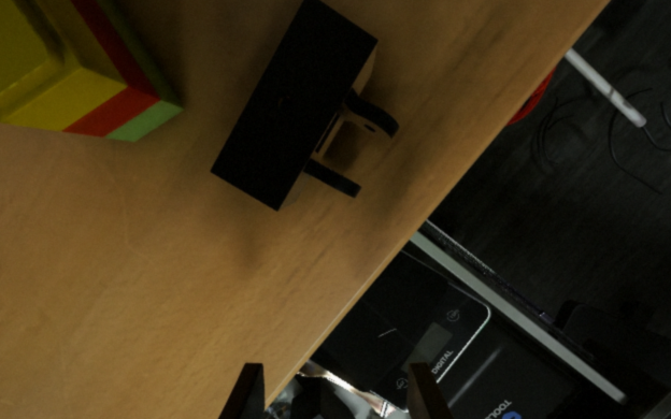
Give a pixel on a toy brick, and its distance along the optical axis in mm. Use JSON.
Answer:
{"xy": [137, 81], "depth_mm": 110}

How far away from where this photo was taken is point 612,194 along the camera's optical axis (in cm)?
109.2

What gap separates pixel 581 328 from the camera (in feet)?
1.222

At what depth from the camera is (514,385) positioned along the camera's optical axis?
29.4 centimetres

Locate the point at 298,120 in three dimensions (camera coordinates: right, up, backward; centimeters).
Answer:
(-1.4, 3.4, -10.6)

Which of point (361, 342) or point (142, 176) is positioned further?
point (361, 342)

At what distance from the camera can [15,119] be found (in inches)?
3.45

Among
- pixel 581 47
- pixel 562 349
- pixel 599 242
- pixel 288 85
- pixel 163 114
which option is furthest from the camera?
pixel 599 242

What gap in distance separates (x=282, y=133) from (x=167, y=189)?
8.1 cm

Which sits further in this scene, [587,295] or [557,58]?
[587,295]

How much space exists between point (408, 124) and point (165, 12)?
131 millimetres

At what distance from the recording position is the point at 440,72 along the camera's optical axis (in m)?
0.139

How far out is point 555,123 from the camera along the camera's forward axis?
104.7 centimetres

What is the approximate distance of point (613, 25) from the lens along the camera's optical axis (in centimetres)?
100.4

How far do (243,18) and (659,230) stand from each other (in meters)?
1.691

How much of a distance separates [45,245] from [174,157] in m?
0.087

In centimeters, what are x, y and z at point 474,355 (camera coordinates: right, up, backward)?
(14.8, -15.5, -29.2)

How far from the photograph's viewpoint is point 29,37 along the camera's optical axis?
0.255 ft

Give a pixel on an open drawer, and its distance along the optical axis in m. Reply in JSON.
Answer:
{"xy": [627, 389], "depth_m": 0.274}
